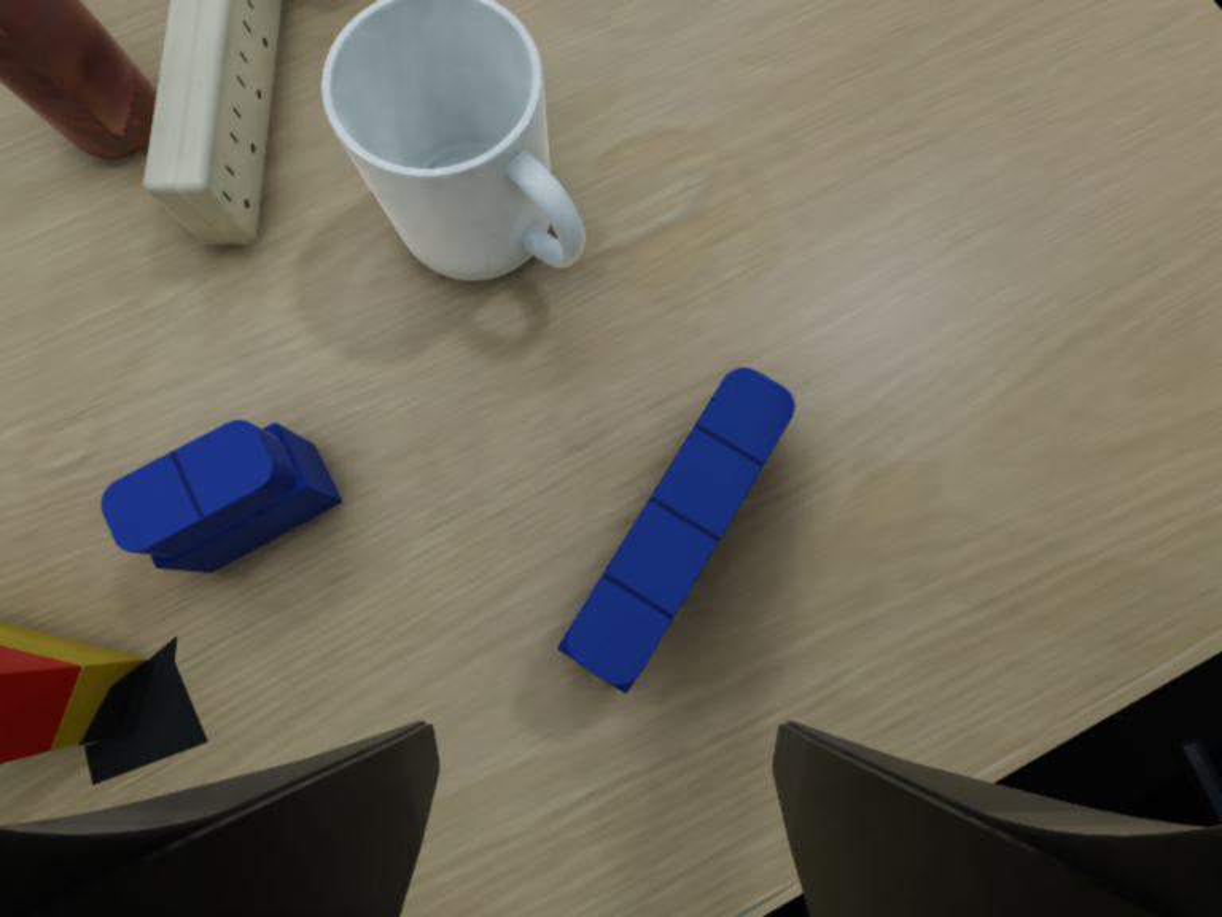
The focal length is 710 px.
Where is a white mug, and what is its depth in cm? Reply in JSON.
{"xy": [406, 128], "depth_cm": 31.3}
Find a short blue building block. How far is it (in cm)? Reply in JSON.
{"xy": [223, 494], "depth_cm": 25.4}
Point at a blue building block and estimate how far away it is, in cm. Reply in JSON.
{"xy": [624, 607], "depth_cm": 24.6}
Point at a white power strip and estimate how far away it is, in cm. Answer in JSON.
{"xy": [234, 97], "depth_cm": 31.7}
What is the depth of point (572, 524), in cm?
31.0
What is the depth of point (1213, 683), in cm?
100.6
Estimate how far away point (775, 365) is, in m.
0.325
